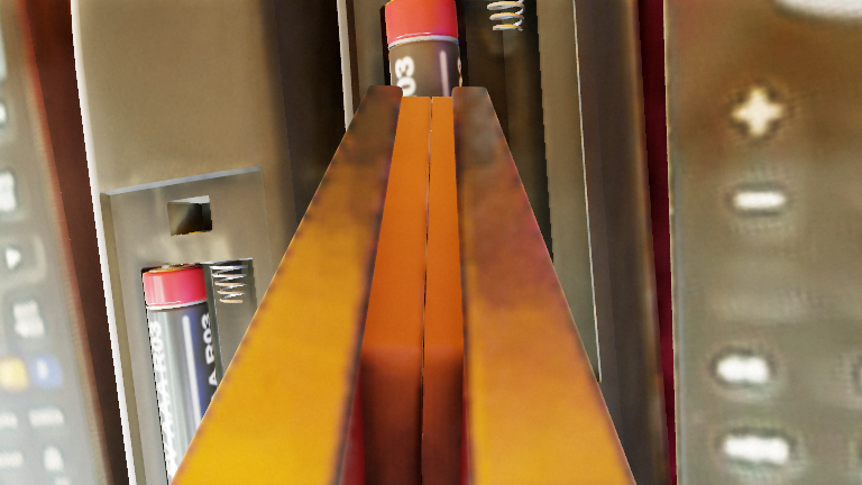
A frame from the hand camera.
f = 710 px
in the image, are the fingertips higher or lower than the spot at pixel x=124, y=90 lower
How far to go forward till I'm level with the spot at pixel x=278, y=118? 3 centimeters
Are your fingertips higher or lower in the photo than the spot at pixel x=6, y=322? higher
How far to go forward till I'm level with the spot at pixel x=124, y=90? 4 centimeters
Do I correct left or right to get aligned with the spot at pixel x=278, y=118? left
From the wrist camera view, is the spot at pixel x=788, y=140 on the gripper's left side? no
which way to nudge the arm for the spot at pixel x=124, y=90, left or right left
